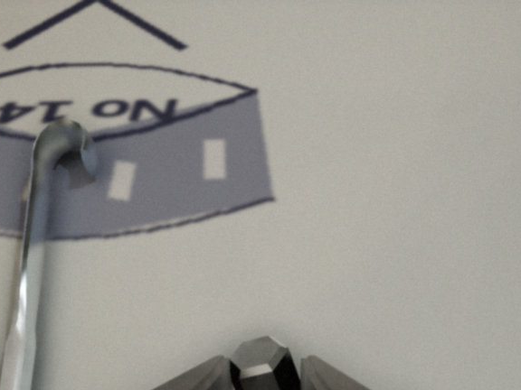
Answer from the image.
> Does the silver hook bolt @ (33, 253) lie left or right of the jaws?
left
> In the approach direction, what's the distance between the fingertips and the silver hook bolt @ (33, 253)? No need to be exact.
3 centimeters
